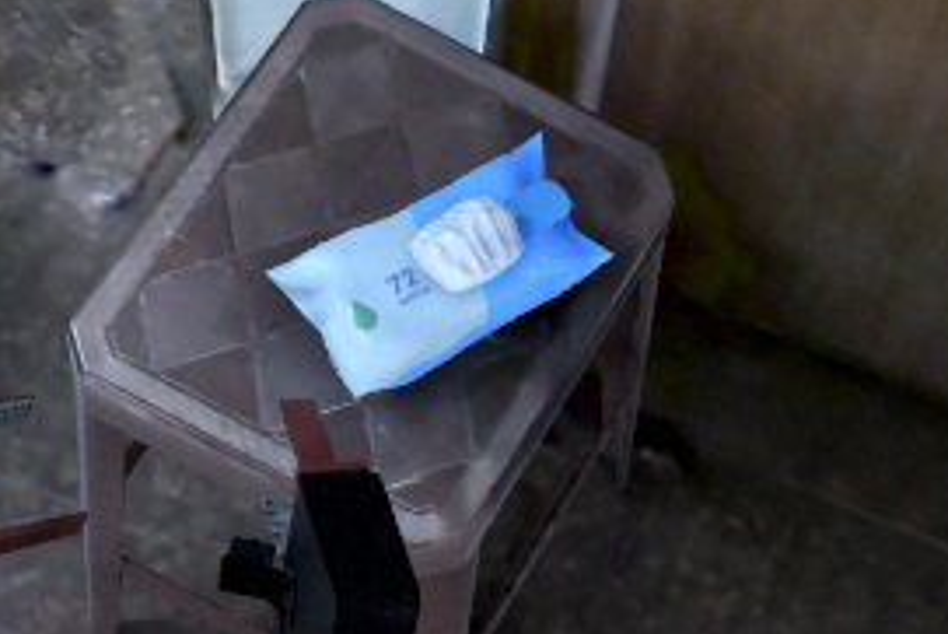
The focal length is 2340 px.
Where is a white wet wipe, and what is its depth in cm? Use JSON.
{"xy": [487, 236], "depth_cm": 154.5}
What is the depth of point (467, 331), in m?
1.555
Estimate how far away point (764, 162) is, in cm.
200.3
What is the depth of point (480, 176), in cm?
158.4
